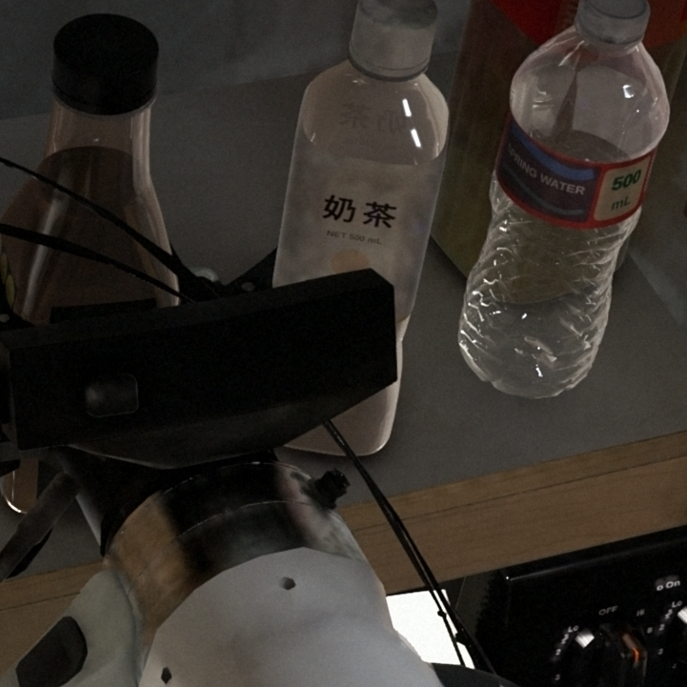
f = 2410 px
[request] Estimate, in the real 3D scene, the distance from the clear bottle seen at column 545, row 246 to the point at column 233, row 384. Measure in m. Answer in JSON.
[reply] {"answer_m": 0.253}
[request] If you stretched a string from the point at column 486, row 393 straight to the point at column 395, row 186, how long would it be? Measure in m. Answer in JSON.
[reply] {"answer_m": 0.175}
[request] So how far away from us is the clear bottle seen at column 545, row 246 in this picture? Measure in m. Answer in JSON.
[reply] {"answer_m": 1.001}
